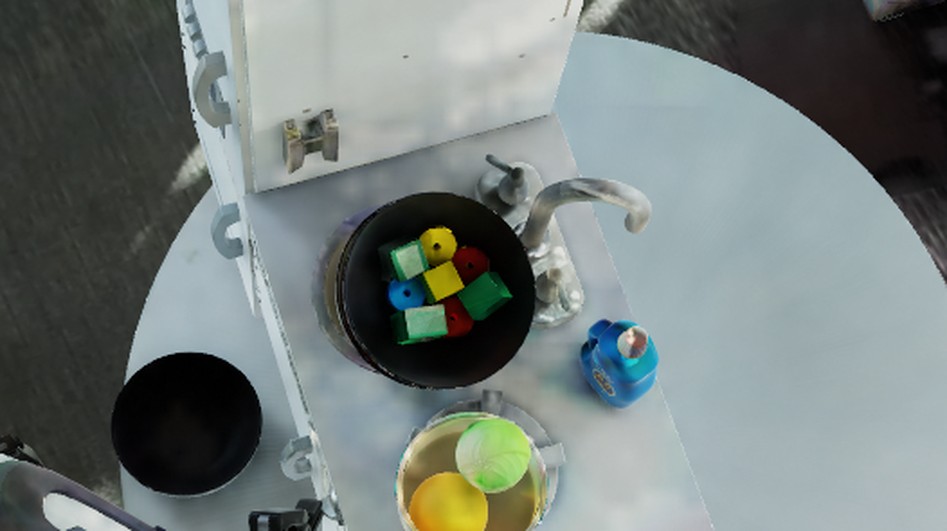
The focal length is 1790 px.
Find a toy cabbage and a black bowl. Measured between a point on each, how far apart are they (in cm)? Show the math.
Toy cabbage: pixel (499, 463), depth ~ 144.1 cm
Black bowl: pixel (366, 314), depth ~ 154.6 cm
Gap in the image plane ~ 16.8 cm
Depth gap = 154.6 - 144.1 = 10.5 cm
Distance = sqrt(gap in the image plane**2 + depth gap**2) = sqrt(16.8**2 + 10.5**2) = 19.8 cm
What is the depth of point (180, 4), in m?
1.734
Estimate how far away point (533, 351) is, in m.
1.608
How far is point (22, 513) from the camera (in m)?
1.159
